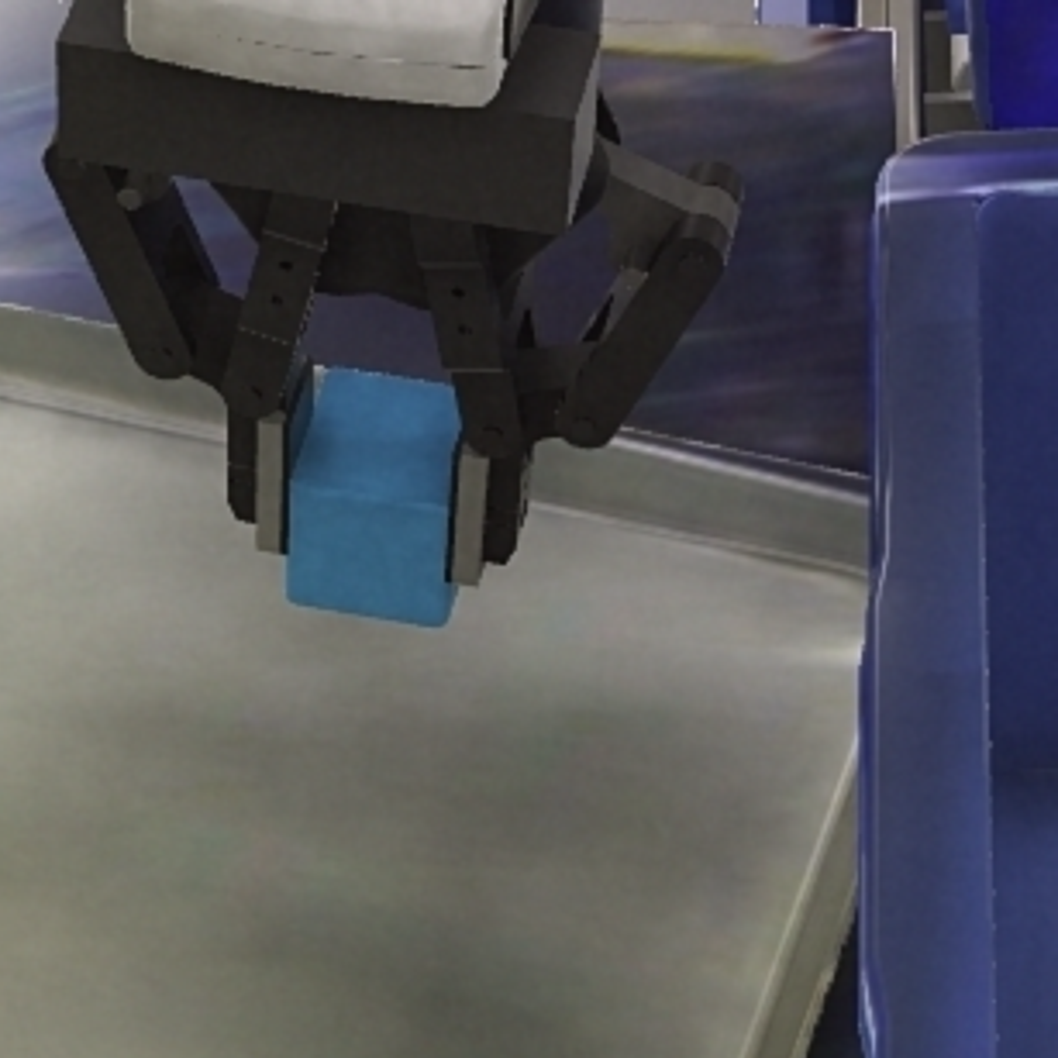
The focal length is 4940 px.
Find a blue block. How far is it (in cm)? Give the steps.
Location: (367, 556)
Opposite edges: (370, 616), (381, 376)
Apparent size = √((381 − 370)² + (616 − 376)²) = 240 px
Real size ≈ 4.9 cm
Depth = focal length × real size / apparent size = 4940 × 4.9 / 240 = 100.9 cm
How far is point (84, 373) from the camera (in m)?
1.149
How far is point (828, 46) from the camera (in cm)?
126.1
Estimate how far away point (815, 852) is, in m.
1.047
